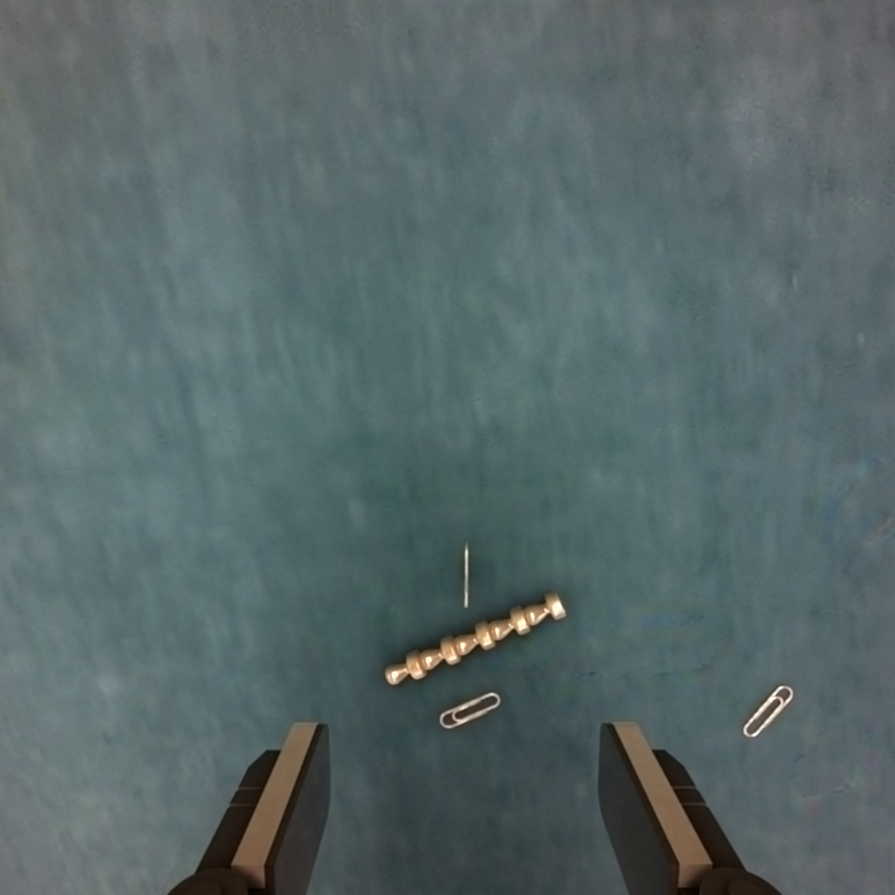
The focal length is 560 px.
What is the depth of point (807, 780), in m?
0.253
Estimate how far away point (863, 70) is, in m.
0.208
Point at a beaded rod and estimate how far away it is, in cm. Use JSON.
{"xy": [533, 614], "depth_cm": 23.2}
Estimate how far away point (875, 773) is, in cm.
25.2
